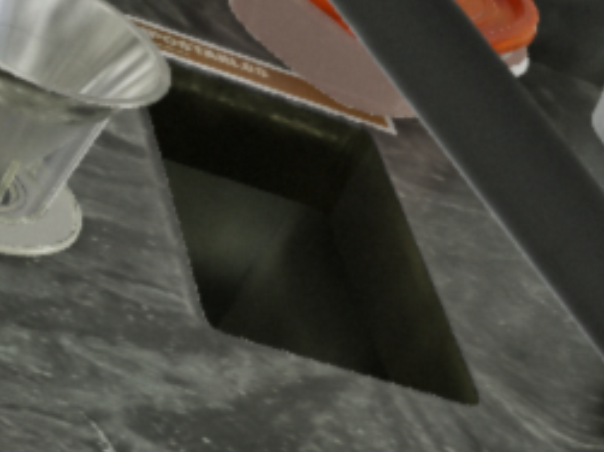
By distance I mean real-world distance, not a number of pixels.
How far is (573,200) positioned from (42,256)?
697 mm

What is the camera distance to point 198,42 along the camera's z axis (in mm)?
1280

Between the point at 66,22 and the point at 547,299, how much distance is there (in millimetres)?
303

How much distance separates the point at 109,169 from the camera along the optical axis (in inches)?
43.83

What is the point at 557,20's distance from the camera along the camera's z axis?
148.1 cm

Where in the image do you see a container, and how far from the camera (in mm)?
(323, 63), 1283 mm

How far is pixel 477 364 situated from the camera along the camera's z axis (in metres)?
1.122

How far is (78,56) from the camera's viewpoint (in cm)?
104.8

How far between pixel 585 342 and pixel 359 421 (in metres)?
0.205

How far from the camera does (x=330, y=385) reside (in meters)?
1.041

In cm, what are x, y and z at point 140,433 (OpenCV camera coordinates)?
(-6.2, 8.0, 94.1)

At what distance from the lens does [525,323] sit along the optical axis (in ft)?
3.876

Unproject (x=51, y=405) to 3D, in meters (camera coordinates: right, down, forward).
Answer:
(-0.095, 0.068, 0.929)

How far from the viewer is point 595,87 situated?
1507mm
